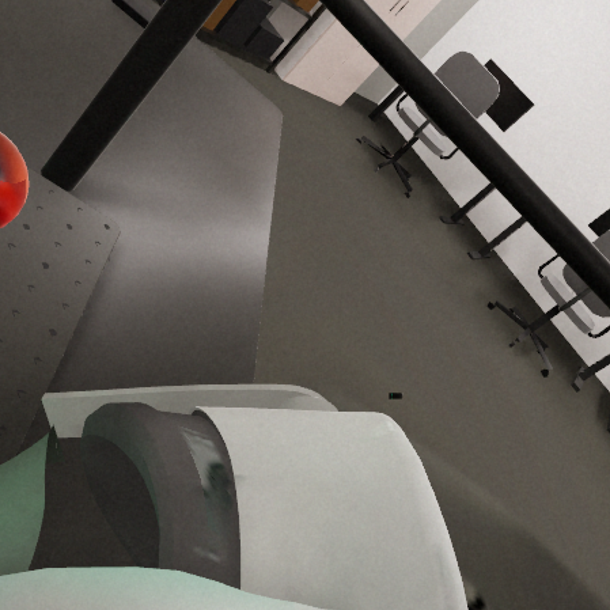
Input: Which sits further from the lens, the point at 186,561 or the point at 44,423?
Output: point at 44,423
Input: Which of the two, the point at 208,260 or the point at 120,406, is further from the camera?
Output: point at 208,260
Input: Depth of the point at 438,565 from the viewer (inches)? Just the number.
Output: 5.7
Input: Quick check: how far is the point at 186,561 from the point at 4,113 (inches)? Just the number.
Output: 20.0
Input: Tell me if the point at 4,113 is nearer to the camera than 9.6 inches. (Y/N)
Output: N
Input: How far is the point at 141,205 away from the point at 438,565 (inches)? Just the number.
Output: 20.0
